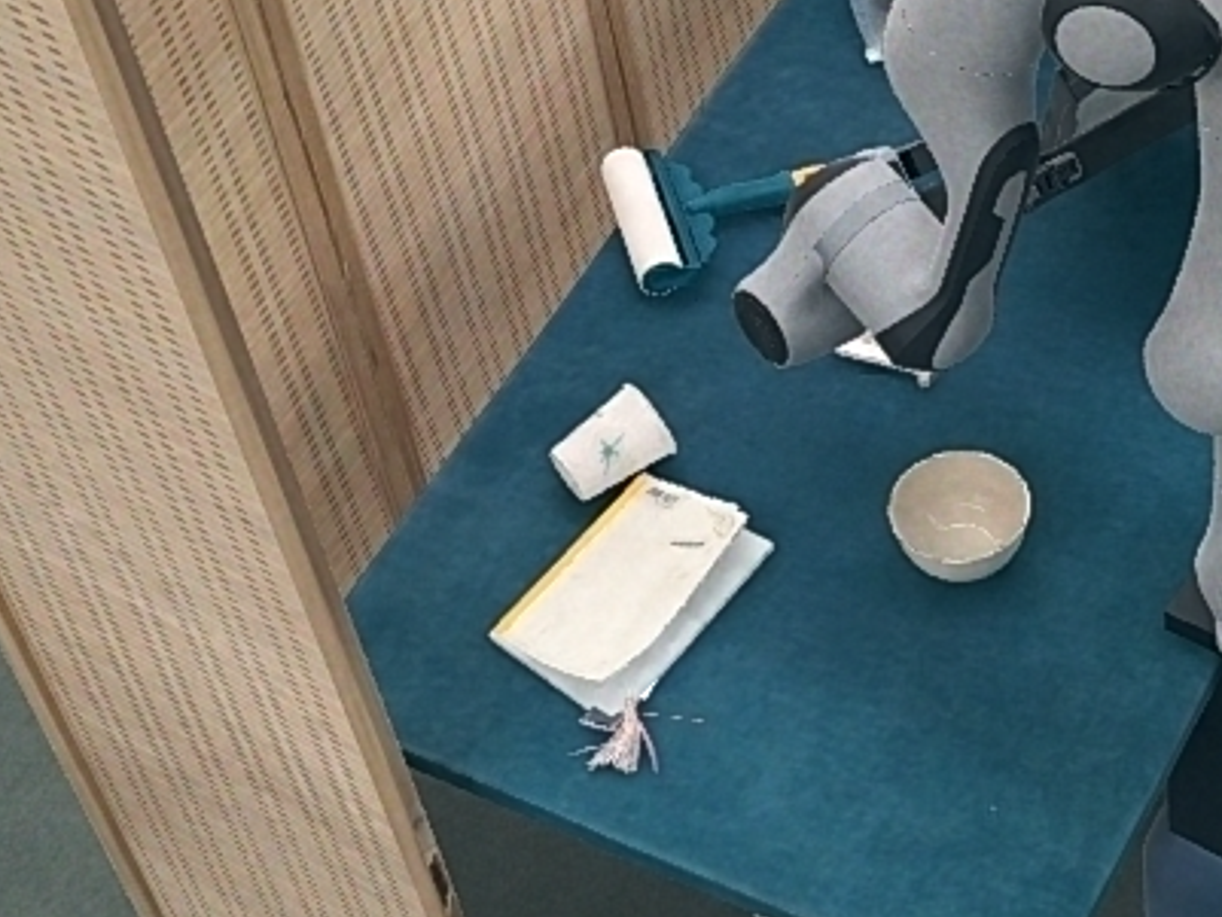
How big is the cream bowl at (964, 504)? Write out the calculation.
Physical size ≈ 11.6 cm
Edges: (889, 516), (1029, 516)
Size in the image = 1029 − 889 = 140 px
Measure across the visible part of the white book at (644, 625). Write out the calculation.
Physical size ≈ 21.8 cm
Edges: (574, 700), (746, 519)
Size in the image = √((746 − 574)² + (700 − 519)²) = 250 px
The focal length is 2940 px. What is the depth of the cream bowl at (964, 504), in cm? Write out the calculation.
Distance from the camera = focal length × physical size ÷ size in the image = 2940 × 11.6 ÷ 140 = 243.6 cm
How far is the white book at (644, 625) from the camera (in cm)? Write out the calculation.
Distance from the camera = focal length × physical size ÷ size in the image = 2940 × 21.8 ÷ 250 = 256.4 cm
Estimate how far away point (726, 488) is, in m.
2.572
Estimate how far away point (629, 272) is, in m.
2.758
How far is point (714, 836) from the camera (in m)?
2.342
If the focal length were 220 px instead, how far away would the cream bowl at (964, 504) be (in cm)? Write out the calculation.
Distance from the camera = focal length × physical size ÷ size in the image = 220 × 11.6 ÷ 140 = 18.2 cm
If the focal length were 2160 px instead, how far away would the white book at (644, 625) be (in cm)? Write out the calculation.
Distance from the camera = focal length × physical size ÷ size in the image = 2160 × 21.8 ÷ 250 = 188.4 cm
